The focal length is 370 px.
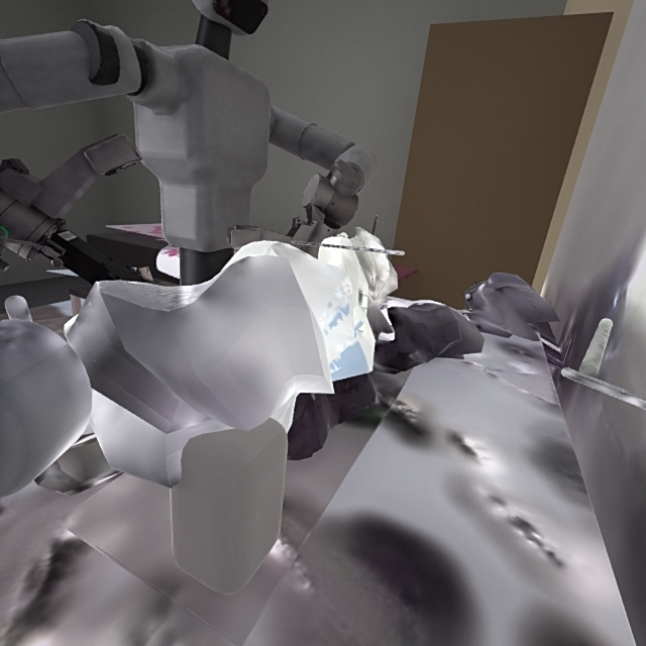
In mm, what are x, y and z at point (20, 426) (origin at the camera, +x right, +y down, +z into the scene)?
(-123, 42, 151)

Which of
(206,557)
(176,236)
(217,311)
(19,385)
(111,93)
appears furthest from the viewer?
(176,236)

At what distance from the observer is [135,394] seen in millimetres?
197

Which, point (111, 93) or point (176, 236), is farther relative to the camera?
point (176, 236)

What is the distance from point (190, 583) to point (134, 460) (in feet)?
0.355

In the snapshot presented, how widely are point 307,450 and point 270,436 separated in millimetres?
149

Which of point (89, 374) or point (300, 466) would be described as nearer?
point (89, 374)

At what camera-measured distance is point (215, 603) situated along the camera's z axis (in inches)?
10.00

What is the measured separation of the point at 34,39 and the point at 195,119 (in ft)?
0.786

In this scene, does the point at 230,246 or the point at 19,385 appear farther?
the point at 230,246

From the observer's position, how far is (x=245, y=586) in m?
0.266

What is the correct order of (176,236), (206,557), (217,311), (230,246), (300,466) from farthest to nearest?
(230,246), (176,236), (300,466), (206,557), (217,311)

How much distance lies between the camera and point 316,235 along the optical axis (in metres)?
0.620

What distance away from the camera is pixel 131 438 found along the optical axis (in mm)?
233

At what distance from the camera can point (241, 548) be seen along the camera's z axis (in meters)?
0.238

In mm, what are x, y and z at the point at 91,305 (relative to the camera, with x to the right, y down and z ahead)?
(-139, -11, 221)

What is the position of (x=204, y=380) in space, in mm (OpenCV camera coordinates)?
(-54, 26, 167)

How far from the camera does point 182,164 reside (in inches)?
28.75

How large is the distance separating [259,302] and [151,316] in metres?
0.055

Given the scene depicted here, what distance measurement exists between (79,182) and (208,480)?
0.347m

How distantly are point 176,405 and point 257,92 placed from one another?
81.5 cm

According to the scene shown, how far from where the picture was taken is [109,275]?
412mm

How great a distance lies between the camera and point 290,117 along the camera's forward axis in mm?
940
